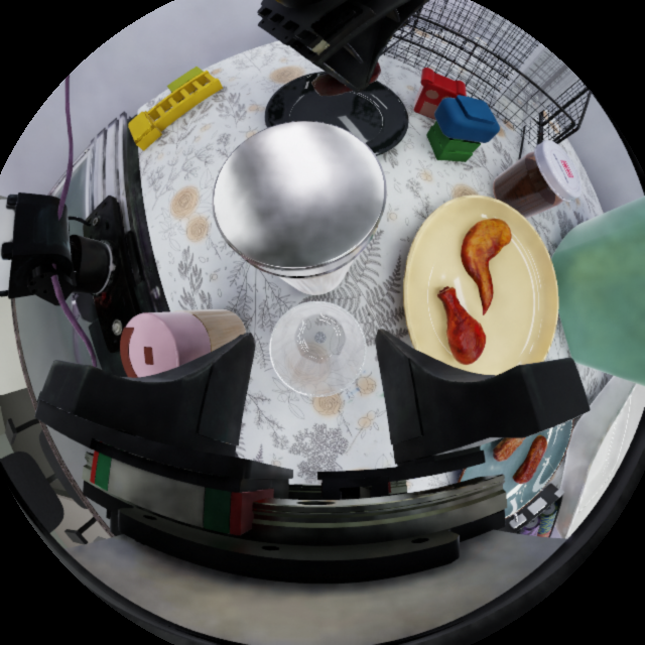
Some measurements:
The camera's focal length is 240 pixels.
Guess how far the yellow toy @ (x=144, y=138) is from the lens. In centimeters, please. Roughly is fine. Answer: 19 cm.
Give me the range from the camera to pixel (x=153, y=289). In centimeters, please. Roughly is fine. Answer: 23 cm.
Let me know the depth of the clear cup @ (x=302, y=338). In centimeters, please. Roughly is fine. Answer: 21 cm.
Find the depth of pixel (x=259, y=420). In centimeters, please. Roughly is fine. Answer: 22 cm.
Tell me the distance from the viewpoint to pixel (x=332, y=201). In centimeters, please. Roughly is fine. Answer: 7 cm.
